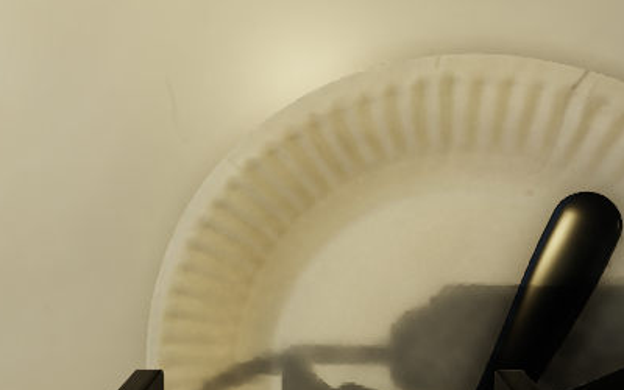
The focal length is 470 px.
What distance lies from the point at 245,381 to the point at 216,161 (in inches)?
3.37

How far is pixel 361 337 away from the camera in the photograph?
17.2 centimetres

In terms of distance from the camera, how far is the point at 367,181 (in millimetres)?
166

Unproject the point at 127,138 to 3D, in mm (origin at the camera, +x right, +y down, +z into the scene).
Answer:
(-78, -24, 201)

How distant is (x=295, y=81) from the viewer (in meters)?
0.181

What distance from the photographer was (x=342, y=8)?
0.175 meters

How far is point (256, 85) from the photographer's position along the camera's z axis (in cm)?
18.5

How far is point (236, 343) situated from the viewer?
179 millimetres

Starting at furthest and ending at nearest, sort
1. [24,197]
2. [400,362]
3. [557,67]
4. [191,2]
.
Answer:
1. [24,197]
2. [191,2]
3. [400,362]
4. [557,67]

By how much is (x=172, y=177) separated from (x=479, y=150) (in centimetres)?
12.1

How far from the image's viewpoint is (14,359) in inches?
8.56

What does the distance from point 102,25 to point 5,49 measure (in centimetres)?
5.2

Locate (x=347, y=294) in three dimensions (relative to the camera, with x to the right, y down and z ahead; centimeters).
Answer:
(1.3, 3.6, 17.3)

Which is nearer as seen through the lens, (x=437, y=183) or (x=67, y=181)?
(x=437, y=183)

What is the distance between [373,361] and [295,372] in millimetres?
30

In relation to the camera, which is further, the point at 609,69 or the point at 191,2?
the point at 191,2

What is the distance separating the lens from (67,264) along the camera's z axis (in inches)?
8.25

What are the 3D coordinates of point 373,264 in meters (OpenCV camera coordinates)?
(0.023, 0.025, 0.171)

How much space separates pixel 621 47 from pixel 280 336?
15.6 centimetres

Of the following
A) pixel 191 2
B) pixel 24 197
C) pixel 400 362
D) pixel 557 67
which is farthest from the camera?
pixel 24 197

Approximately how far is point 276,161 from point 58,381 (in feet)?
0.472

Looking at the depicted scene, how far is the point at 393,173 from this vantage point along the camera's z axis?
0.164 metres

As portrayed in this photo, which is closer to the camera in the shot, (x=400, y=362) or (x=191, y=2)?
(x=400, y=362)
